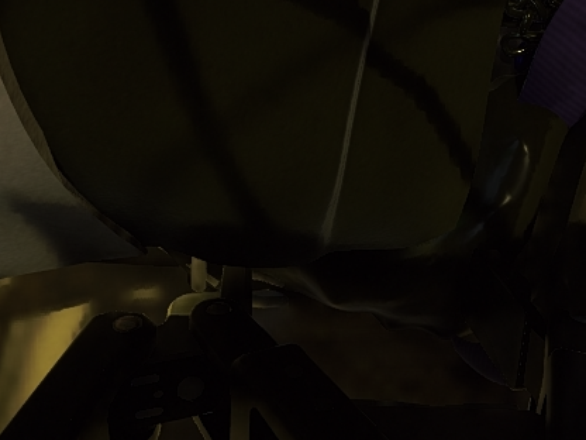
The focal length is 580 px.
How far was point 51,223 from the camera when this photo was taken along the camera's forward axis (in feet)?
0.345

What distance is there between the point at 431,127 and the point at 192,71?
62 millimetres

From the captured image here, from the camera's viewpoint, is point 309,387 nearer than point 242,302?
Yes

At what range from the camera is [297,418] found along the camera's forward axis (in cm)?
8.3

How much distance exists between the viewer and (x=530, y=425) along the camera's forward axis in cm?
9.6

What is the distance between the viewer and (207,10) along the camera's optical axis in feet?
0.302

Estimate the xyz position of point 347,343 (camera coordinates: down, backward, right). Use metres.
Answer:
(0.040, -0.188, 0.017)

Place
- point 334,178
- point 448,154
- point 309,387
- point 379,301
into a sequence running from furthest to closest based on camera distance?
point 379,301
point 448,154
point 334,178
point 309,387

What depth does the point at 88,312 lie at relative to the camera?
187mm

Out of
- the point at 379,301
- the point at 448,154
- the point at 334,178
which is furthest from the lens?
the point at 379,301

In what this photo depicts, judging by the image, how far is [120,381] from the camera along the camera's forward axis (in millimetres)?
100

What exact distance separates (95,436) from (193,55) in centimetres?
6.3

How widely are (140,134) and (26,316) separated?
115 mm

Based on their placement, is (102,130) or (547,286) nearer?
(102,130)

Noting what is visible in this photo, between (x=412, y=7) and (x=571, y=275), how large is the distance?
66mm

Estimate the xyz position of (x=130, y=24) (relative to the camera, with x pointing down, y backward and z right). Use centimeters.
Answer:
(-2.9, -8.5, -2.4)

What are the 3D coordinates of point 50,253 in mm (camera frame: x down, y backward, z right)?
(7, -115, -49)

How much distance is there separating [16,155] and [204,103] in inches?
1.25

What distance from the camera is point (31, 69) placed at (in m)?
0.081

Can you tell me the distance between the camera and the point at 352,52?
10.9cm

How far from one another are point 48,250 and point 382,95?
76 mm

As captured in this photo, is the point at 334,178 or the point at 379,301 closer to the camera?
the point at 334,178

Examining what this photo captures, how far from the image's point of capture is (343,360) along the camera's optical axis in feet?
0.596
